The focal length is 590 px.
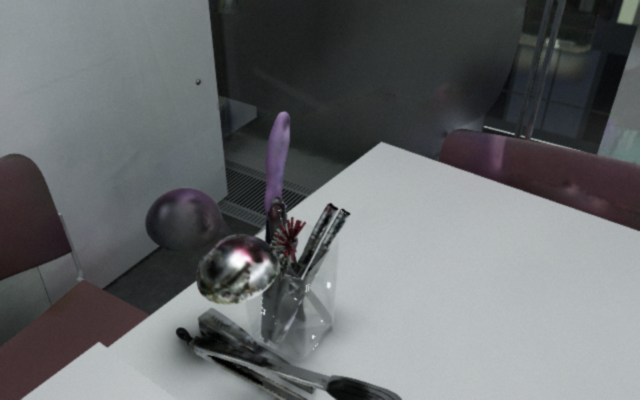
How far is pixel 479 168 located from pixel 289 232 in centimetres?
78.1

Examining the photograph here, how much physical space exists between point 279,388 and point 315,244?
0.649ft

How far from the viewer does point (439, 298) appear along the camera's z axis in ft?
3.021

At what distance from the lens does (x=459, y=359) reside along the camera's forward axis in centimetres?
82.2

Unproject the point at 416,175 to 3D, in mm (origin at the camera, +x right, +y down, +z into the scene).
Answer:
(200, -51, 1217)

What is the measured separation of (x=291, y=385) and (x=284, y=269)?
18.7 centimetres

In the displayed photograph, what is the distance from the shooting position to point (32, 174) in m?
1.221

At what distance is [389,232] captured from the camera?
105.7 cm

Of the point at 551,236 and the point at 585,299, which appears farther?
the point at 551,236

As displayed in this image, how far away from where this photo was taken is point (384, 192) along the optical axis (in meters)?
1.163

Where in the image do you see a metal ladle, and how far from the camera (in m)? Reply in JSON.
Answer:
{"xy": [239, 268], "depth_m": 0.582}

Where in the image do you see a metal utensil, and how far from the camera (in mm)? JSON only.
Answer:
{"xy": [313, 240], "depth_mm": 771}

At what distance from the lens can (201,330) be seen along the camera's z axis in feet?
2.739

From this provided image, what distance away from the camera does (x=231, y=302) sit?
22.97 inches

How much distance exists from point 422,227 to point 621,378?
1.319 feet

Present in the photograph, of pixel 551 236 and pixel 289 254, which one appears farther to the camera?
pixel 551 236

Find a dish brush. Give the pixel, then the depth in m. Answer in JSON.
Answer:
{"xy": [287, 237], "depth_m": 0.683}

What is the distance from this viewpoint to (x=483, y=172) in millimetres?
1341

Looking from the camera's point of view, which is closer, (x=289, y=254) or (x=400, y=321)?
(x=289, y=254)

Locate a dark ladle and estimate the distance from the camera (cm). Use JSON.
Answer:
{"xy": [187, 215], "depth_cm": 66.7}

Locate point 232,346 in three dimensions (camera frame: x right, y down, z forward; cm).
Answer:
(-12.2, 20.4, 81.6)
